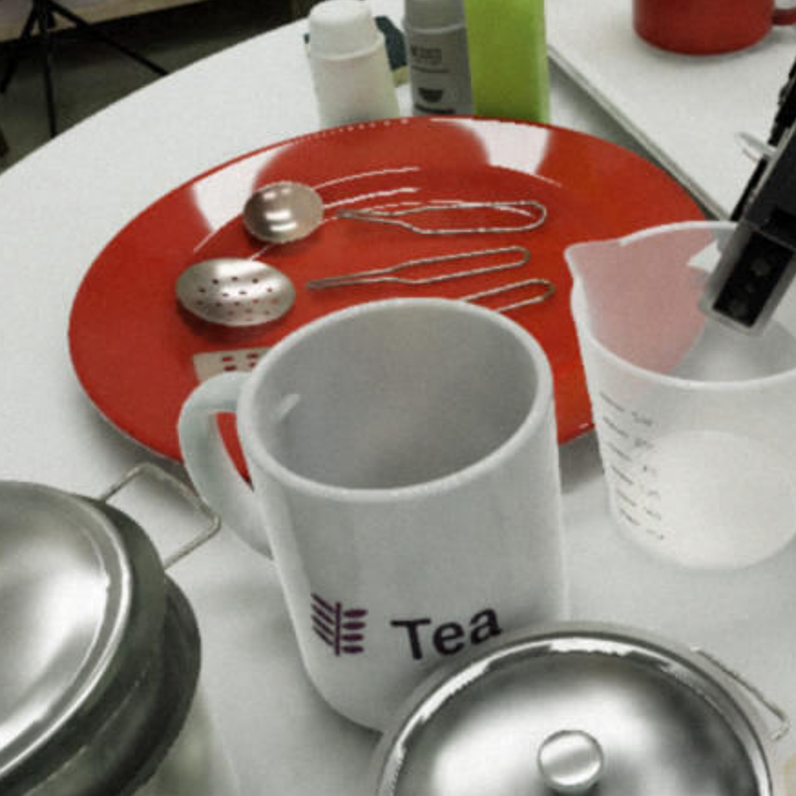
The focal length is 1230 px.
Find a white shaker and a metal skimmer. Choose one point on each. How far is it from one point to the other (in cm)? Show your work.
White shaker: pixel (345, 68), depth ≈ 58.9 cm
Metal skimmer: pixel (205, 276), depth ≈ 51.7 cm
Gap across the image ≈ 11.5 cm
Depth gap = 58.9 − 51.7 = 7.2 cm
Distance = √(gap across the image² + depth gap²) = √(11.5² + 7.2²) = 13.6 cm
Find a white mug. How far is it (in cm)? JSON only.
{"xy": [378, 442], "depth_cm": 37.6}
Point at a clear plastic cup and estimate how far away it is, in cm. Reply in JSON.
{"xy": [669, 426], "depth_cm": 34.4}
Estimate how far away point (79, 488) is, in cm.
43.6
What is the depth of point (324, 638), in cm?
32.8
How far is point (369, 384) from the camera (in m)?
0.363
